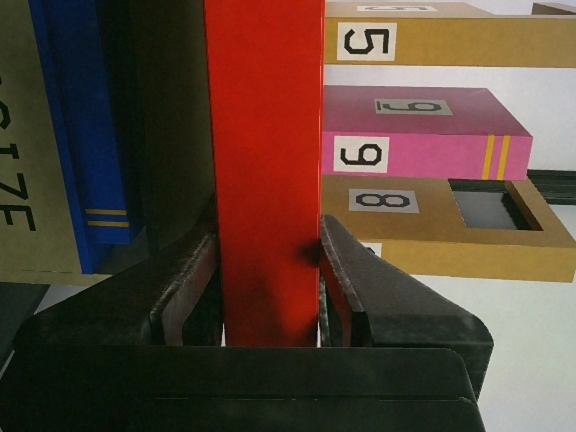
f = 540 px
Input: Need the closer of the red volume at (253, 202) and the book at (436, 121) to the camera.
Output: Checking the red volume at (253, 202) against the book at (436, 121), the one with less depth is the red volume.
Input: I need to know: is the spot at (389, 90) over 10 inches from the camera?
Output: yes
Input: please estimate depth for the spot at (213, 125)
No need to be exact.
Output: The spot at (213, 125) sits 5 inches from the camera.
Input: Of the two, the spot at (468, 255) and the spot at (513, 413), which is closest to the camera?
Output: The nearer to the camera, of the spot at (468, 255) and the spot at (513, 413), is the spot at (468, 255).
Input: Which is closest to the camera between the spot at (517, 147) and the spot at (247, 53)?
Output: In the comparison between the spot at (517, 147) and the spot at (247, 53), the closer to the camera is the spot at (247, 53).
Input: Tell me the distance from the viewpoint to the spot at (282, 345). No need to be exact.
Output: The spot at (282, 345) has a depth from the camera of 6 inches.
